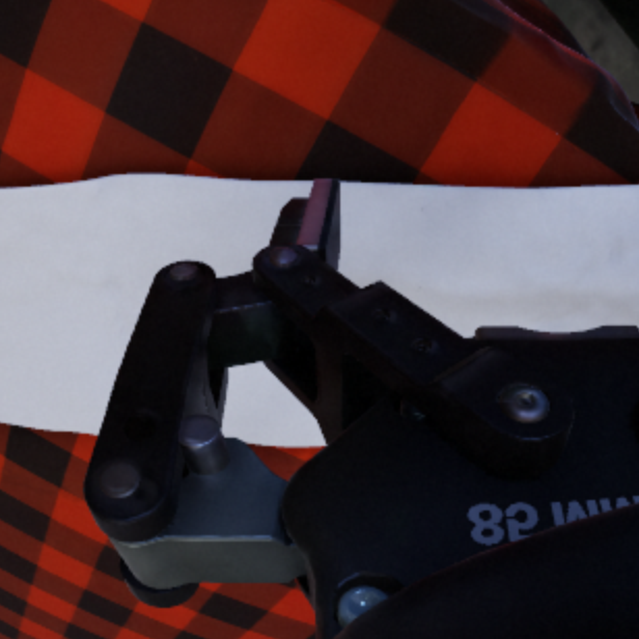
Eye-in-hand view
Q1. Depth estimate for the point at (73,5), please. Answer in a sentence.
A1. The estimated depth of the point at (73,5) from the camera is 20.5 centimetres.

Q2. Depth estimate for the point at (409,403), please. Answer in a sentence.
A2. The estimated depth of the point at (409,403) from the camera is 8.7 centimetres.

Q3. Depth estimate for the point at (289,310), please. Answer in a sentence.
A3. The estimated depth of the point at (289,310) from the camera is 10.6 centimetres.

Q4. Depth estimate for the point at (119,127), please. Answer in a sentence.
A4. The estimated depth of the point at (119,127) from the camera is 23.1 centimetres.

Q5. Depth estimate for the point at (32,7), please. Answer in a sentence.
A5. The estimated depth of the point at (32,7) from the camera is 20.6 centimetres.

Q6. Depth estimate for the point at (208,573), please. Answer in a sentence.
A6. The estimated depth of the point at (208,573) from the camera is 8.1 centimetres.

Q7. What's the distance to the point at (440,287) from the camera position? Answer in a sentence.
A7. The image puts the point at (440,287) at a depth of 24.0 centimetres.

Q8. how far the point at (409,403) from the point at (208,573)
Answer in a sentence.
A8. A straight line from the point at (409,403) to the point at (208,573) would be 3.7 centimetres long.

